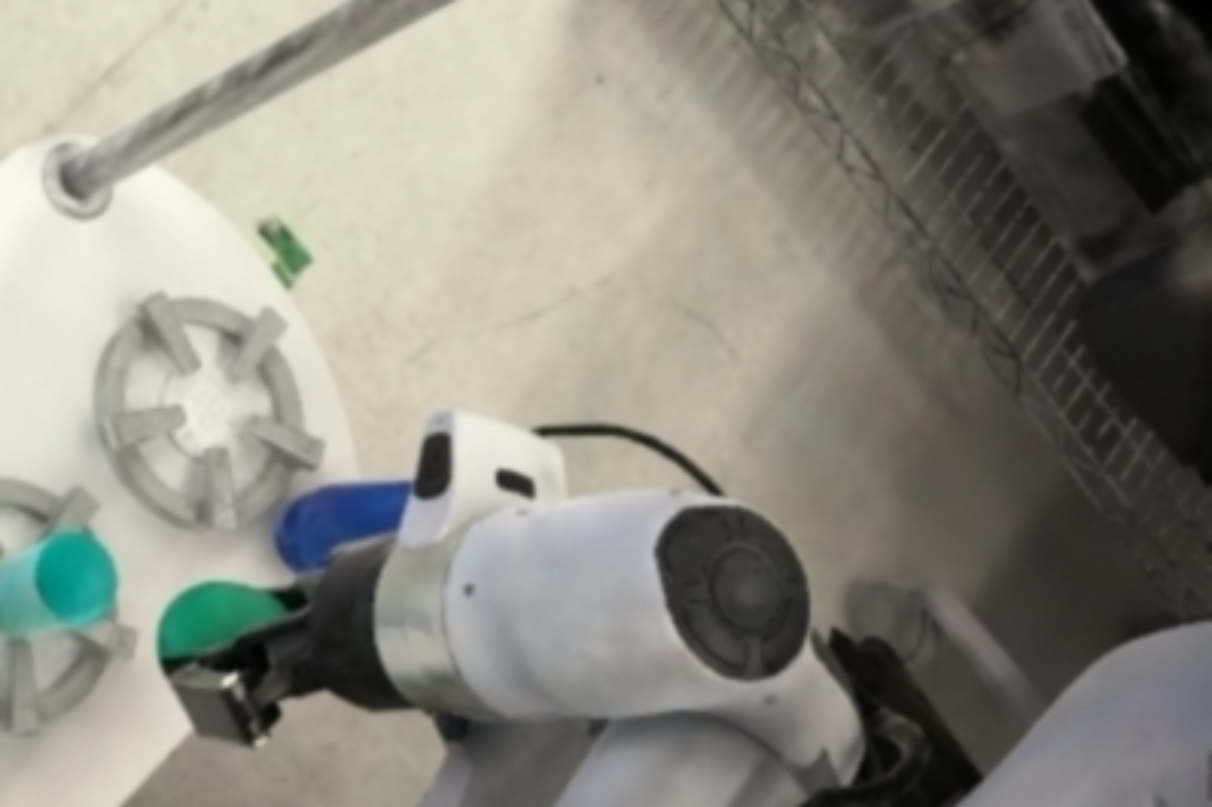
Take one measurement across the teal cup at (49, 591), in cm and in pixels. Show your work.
Physical size ≈ 4.4 cm
Edges: (28, 548), (67, 626)
Size in the image = sqrt((67 - 28)^2 + (626 - 548)^2) = 87 px
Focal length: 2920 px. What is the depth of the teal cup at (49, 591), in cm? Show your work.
Distance from the camera = focal length * physical size / size in the image = 2920 * 4.4 / 87 = 147.7 cm
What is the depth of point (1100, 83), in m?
2.47
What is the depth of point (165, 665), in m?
1.37
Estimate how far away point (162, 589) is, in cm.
158.2
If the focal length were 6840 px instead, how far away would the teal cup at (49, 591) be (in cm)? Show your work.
Distance from the camera = focal length * physical size / size in the image = 6840 * 4.4 / 87 = 345.9 cm
